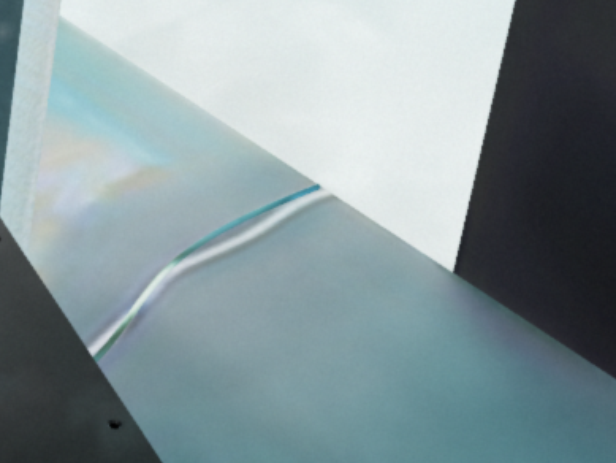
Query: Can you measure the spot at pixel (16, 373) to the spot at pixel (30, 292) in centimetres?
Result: 9
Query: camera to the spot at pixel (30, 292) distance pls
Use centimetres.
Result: 167
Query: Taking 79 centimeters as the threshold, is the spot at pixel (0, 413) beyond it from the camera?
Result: yes
